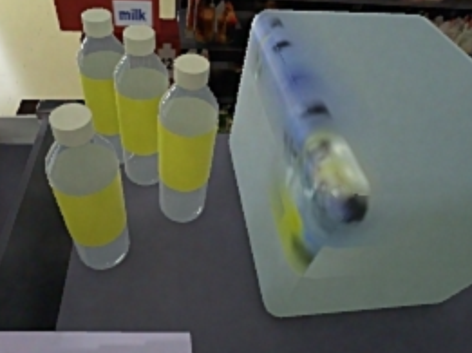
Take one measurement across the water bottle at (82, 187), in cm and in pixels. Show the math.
Actual size ~ 6.8 cm
Edges: (54, 197), (120, 175)
Apparent size = sqrt((120 - 54)**2 + (197 - 175)**2) = 70 px
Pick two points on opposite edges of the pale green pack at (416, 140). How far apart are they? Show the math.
Actual size ~ 36.3 cm
Edges: (405, 14), (431, 304)
Apparent size = sqrt((431 - 405)**2 + (304 - 14)**2) = 291 px
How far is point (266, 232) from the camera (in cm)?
40.4
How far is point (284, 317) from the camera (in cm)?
43.2
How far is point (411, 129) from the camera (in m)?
0.299
